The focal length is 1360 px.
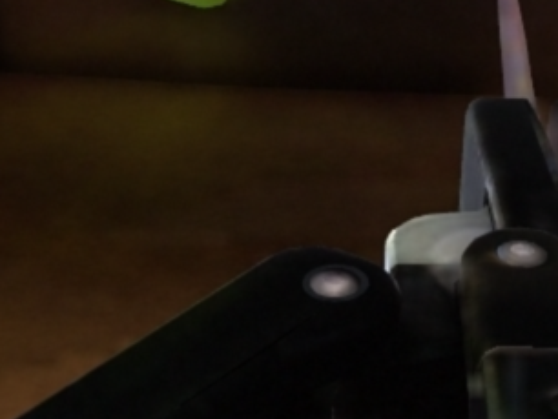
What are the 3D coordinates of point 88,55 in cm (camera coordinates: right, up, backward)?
(-5.1, 4.1, -36.2)

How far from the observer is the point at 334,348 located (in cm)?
11.6

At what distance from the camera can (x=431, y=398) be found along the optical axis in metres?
0.125

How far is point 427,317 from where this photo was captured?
0.128m

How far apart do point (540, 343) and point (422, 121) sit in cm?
21.0

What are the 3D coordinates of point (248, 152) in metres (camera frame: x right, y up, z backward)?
(-0.007, 0.013, -0.297)

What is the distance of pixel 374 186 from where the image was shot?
0.887ft

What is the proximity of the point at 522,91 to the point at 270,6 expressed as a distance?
174mm

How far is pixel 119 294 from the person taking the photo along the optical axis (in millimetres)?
226

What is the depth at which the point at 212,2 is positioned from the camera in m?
0.343

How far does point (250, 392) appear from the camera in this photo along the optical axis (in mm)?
110

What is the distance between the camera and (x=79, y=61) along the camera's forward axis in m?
0.363

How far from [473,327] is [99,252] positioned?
0.132 metres

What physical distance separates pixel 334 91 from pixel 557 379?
255mm

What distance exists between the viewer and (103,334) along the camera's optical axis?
0.214 meters

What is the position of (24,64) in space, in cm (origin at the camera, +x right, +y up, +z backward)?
(-6.9, 3.9, -36.6)
